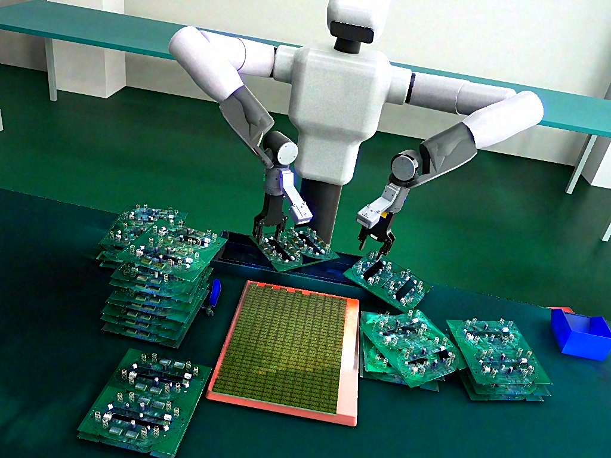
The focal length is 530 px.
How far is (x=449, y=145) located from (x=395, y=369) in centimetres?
53.4

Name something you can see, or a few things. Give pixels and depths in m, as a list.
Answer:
- stacked circuit board panel (113, 238): 1.335 m
- green circuit board panel (280, 267): 1.383 m

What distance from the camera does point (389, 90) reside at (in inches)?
57.36

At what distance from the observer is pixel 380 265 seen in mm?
1498

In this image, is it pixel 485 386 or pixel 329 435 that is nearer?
pixel 329 435

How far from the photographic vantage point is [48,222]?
4.825 ft

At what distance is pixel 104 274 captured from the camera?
1.31 metres

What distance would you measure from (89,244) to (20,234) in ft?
0.59

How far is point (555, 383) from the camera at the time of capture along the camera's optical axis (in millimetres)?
1216

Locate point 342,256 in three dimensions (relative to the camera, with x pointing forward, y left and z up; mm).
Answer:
(1497, -105, -76)

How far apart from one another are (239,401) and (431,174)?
671mm

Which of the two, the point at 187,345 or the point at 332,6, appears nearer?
the point at 187,345

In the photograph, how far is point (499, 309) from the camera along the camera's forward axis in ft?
4.69

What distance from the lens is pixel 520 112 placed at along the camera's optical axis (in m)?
1.26

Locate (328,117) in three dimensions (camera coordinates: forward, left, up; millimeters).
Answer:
(1480, -64, 311)

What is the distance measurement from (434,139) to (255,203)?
2.13 m

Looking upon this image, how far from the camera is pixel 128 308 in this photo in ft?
3.74

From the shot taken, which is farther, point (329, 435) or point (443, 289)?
point (443, 289)
